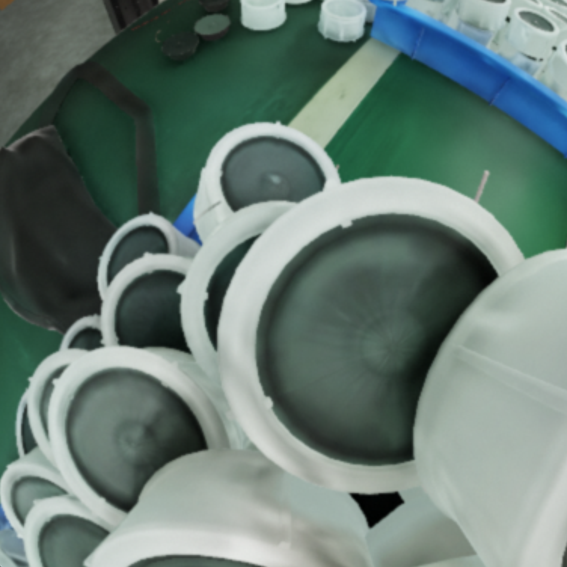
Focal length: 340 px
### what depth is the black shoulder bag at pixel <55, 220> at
Approximately 27.7 cm.

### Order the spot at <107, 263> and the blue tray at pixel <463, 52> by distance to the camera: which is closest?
The spot at <107, 263> is closest.

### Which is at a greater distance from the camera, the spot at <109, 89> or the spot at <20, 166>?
The farther one is the spot at <109, 89>.

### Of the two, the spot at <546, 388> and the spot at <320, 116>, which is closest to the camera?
Should be the spot at <546, 388>.

